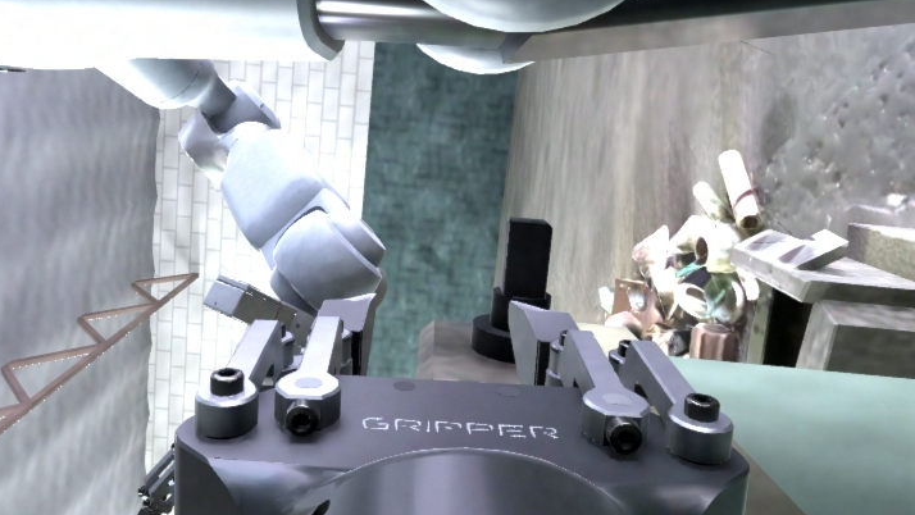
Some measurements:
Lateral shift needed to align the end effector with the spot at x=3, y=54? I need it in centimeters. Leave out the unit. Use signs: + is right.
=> -21.4
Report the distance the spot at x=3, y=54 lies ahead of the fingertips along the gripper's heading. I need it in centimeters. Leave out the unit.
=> 13.4
